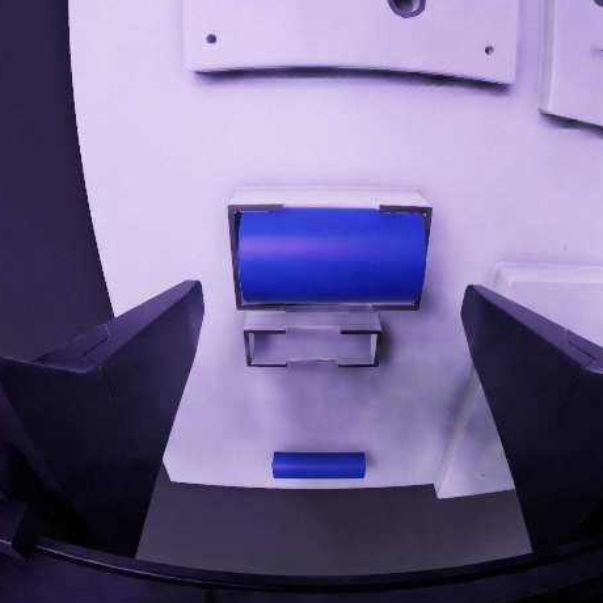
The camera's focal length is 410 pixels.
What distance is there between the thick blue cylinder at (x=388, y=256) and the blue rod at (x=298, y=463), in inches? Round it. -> 5 inches
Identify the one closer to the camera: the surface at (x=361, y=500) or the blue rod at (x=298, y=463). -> the blue rod at (x=298, y=463)
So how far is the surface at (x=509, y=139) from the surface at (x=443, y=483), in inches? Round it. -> 7 inches
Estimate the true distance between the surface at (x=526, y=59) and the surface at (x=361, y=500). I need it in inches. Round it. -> 10 inches
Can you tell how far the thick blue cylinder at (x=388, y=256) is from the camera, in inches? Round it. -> 5 inches
